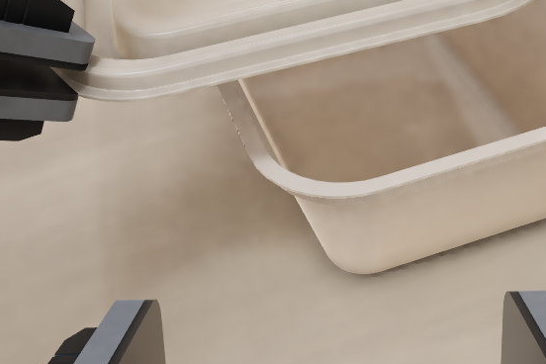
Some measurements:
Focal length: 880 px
> Tell me how far the end effector's fingertips are from the surface at (285, 13). (Unit: cm) Reply in plain English.
roughly 8.6 centimeters
